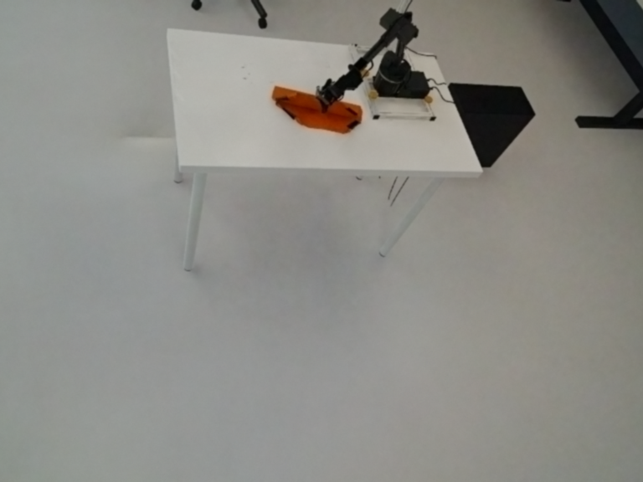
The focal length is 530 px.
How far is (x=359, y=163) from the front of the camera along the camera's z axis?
1.661 meters

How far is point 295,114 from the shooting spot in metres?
1.689

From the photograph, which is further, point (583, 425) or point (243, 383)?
point (583, 425)

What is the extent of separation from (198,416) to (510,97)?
6.609 ft

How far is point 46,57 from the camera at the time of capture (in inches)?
97.01

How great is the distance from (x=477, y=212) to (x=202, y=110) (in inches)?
64.02

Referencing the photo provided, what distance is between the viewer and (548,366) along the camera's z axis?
2.354 m

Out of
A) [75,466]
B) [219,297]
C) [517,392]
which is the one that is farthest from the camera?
[517,392]

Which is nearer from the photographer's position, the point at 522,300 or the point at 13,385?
the point at 13,385

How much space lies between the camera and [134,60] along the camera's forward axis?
102.39 inches

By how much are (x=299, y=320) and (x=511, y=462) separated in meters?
0.997

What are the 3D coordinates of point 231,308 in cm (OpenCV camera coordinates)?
(-35.3, 26.4, 208.5)

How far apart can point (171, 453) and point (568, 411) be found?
1630 mm

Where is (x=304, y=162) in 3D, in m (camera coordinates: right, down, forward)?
(-0.052, -0.236, 1.601)

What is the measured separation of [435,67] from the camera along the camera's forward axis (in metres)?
2.021

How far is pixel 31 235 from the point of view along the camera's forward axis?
2.015 metres

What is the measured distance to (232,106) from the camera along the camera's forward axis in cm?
163.6

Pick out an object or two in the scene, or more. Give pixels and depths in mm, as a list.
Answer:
- orange cloth (311,110): 1718 mm
